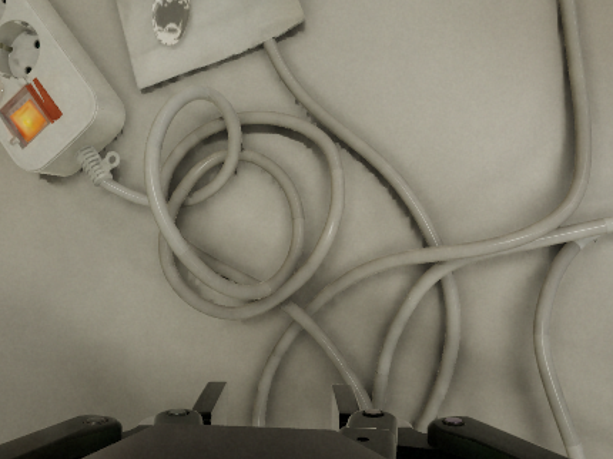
[request] Let me know the depth of the white power cable @ (448, 261).
[reply] 317mm.
[request] I'd like the distance from the camera to the white power strip @ (14, 80).
[reply] 373mm.
[request] Estimate the camera's range to the clear plastic spoon @ (170, 3).
[reply] 378mm.
[request] distance camera the flat white rectangle @ (244, 9)
[reply] 369mm.
[request] Estimate the true distance between the surface at (595, 203) and the flat white rectangle @ (244, 9).
[reply] 245mm.
[request] Determine whether the surface at (143, 262) is positioned at a distance of less than 190mm from the camera. (yes/no)
[reply] No.
[request] How far is the surface at (146, 96) from me, looking through this camera?
[reply] 396mm.
